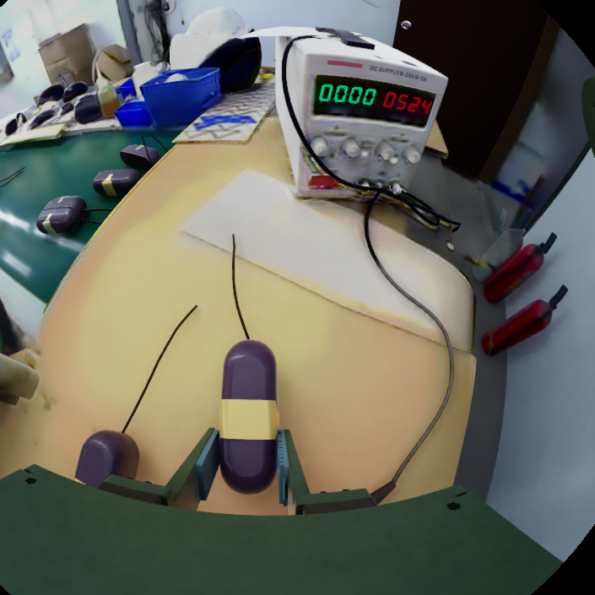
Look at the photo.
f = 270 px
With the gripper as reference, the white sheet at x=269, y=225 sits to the right.
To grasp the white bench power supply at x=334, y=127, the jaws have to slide right.
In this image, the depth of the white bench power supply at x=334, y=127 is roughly 8.3 in.
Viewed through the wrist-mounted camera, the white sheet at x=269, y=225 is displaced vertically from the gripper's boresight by 6.9 in up.
